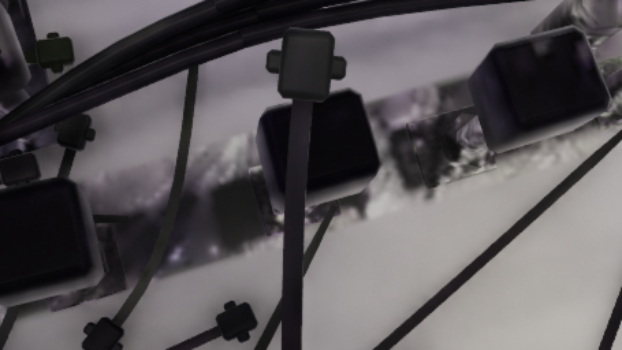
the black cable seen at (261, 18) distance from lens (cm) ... 18.6
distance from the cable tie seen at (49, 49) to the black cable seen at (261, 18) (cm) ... 8.0
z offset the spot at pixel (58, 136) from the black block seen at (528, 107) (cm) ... 5.3
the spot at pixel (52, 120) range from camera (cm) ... 18.2
